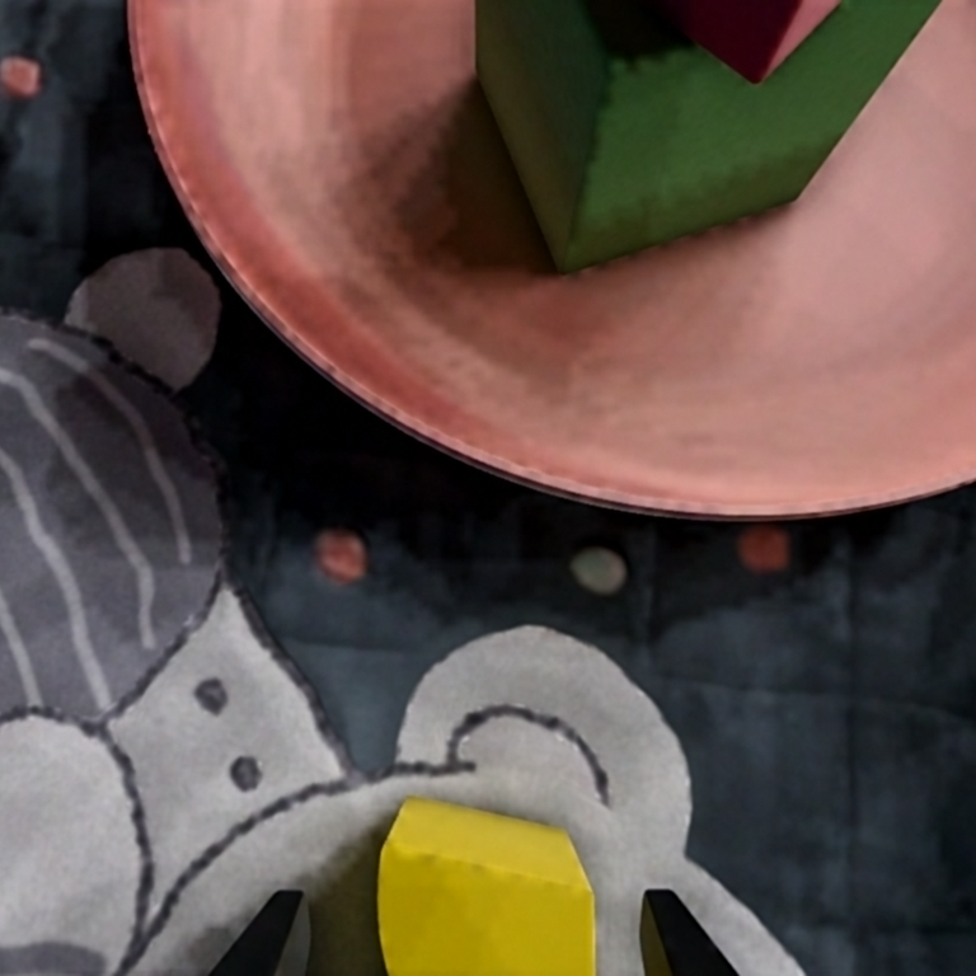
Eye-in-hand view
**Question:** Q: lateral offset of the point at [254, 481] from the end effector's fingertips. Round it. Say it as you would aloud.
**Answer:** Left by four centimetres

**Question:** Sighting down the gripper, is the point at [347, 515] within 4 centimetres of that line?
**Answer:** Nope

